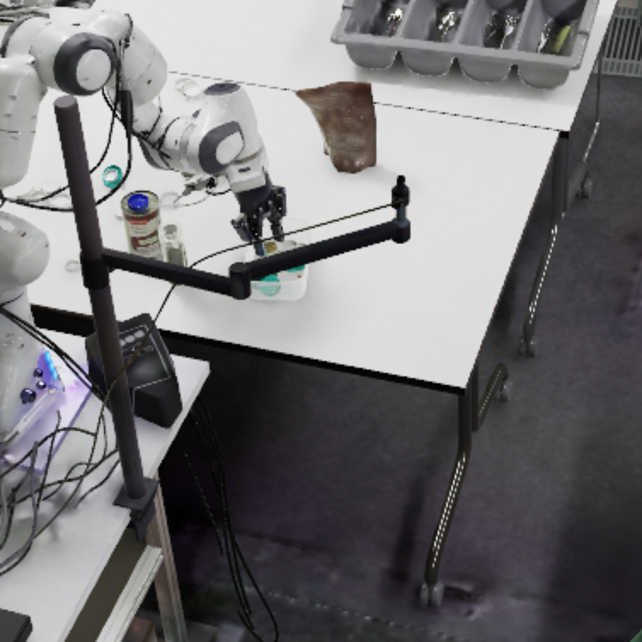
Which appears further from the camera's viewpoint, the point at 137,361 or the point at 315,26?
the point at 315,26

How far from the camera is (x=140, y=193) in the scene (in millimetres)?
3463

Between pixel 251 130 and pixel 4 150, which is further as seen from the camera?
pixel 251 130

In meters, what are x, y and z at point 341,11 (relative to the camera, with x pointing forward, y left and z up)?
(4.056, -0.046, 0.696)

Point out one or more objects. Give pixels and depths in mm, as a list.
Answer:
- grey cutlery tray (419, 36): 3931 mm
- dark brown pouch (341, 126): 3587 mm

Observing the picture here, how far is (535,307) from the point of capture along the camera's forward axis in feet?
13.815

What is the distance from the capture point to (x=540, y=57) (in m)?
3.718

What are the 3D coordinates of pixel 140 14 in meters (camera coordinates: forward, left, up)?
(4.091, 0.409, 0.695)

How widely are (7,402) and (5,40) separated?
0.611m

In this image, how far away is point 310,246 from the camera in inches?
104.55

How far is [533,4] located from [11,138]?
143.0 cm

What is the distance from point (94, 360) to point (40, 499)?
298 mm

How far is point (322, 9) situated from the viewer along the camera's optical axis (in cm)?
406.5

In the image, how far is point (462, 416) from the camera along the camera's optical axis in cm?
374.8

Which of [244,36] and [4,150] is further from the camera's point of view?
[244,36]

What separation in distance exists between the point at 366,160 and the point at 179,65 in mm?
562

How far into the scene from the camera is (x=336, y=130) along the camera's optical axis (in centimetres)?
360.0

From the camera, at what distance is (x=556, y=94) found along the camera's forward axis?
3.787 meters
